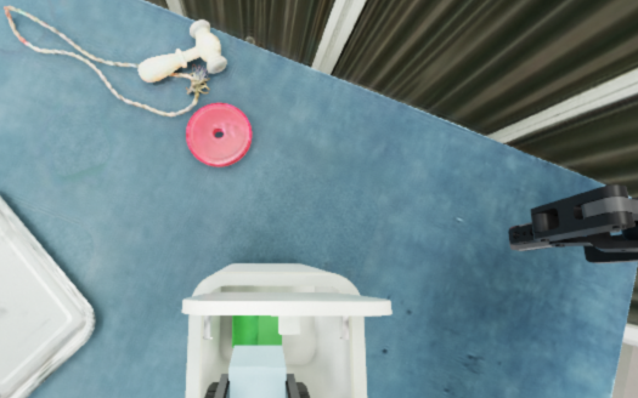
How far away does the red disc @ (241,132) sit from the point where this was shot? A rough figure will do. 40 centimeters
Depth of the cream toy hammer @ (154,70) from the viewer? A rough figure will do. 37 centimeters
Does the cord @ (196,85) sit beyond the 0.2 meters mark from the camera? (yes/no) yes
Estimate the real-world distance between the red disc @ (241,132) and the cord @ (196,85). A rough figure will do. 10 centimeters
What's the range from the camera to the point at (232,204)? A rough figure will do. 39 centimeters
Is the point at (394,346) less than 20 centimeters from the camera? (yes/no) no
